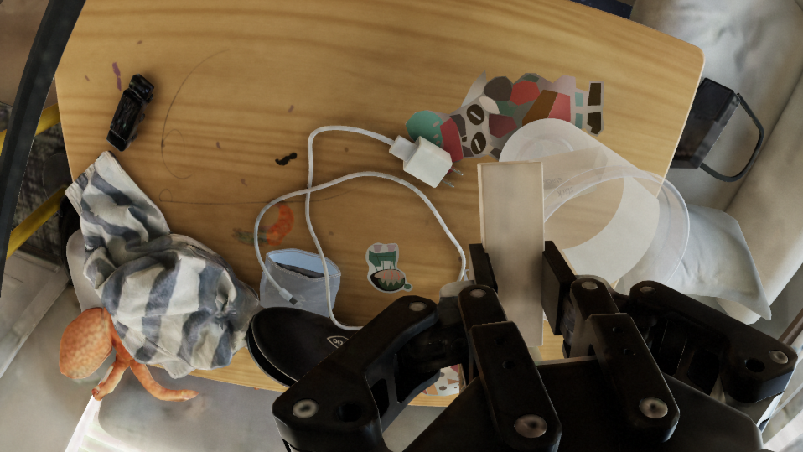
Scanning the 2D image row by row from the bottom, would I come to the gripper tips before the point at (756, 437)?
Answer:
no
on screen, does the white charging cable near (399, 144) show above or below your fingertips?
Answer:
above
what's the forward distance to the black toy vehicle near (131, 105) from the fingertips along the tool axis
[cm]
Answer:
13.6cm
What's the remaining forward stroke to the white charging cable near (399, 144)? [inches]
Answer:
6.3in
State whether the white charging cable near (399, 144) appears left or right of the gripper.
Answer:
left
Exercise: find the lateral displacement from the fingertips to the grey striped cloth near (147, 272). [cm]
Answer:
left: 28.2cm
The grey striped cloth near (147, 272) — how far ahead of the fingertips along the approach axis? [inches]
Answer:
4.5in
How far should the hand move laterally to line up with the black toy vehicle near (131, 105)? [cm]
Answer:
left: 28.5cm
